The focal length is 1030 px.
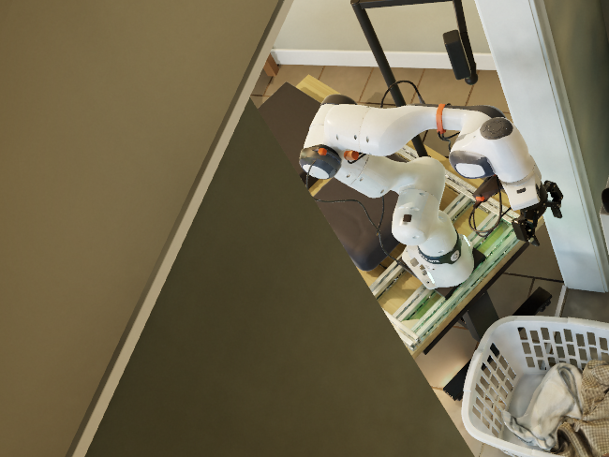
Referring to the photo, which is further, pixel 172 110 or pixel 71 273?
pixel 172 110

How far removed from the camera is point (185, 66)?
116.1cm

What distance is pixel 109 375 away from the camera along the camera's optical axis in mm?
1087

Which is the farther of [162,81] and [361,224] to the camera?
[361,224]

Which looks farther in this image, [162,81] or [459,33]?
[459,33]

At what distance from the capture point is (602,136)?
2986 mm

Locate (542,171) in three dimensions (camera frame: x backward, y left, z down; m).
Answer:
(-2.768, -0.645, -0.153)

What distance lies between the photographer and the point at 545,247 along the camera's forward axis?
3.370m

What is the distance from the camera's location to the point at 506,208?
3011 millimetres

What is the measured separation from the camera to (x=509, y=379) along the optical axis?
3.092m

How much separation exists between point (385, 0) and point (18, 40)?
1809mm

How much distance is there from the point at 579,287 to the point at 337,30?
144.1cm

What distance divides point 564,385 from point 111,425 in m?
2.095

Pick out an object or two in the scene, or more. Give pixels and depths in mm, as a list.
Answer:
- white laundry basket (514, 448): 2763 mm
- white towel (556, 389): 2979 mm

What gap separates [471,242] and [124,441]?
1952 mm

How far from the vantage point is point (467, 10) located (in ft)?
12.008

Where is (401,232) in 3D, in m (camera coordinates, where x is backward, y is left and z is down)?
(-2.632, -0.249, 0.011)

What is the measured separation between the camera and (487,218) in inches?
118.69
